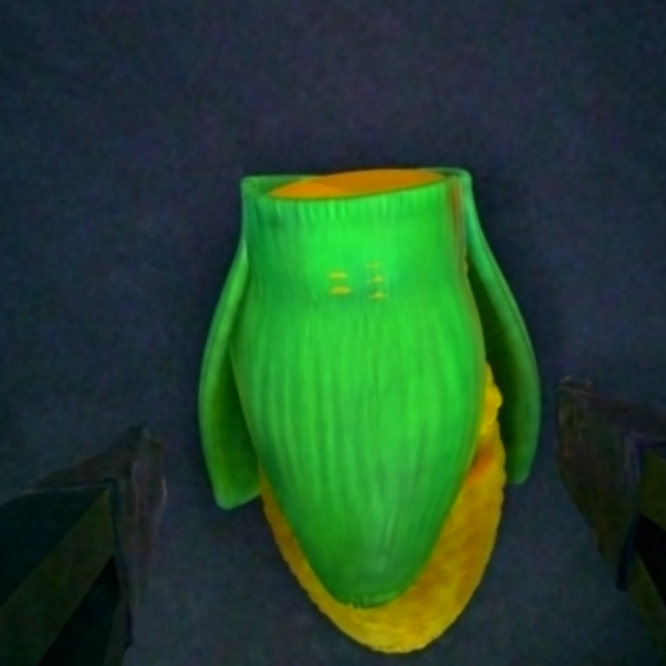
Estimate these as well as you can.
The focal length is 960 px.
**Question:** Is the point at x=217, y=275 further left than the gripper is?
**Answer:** Yep

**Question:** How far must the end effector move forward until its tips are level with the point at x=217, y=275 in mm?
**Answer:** 24mm

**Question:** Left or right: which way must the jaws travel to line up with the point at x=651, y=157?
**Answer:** Right

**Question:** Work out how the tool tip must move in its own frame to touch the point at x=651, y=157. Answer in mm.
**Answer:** 51mm right, 33mm up and 32mm forward

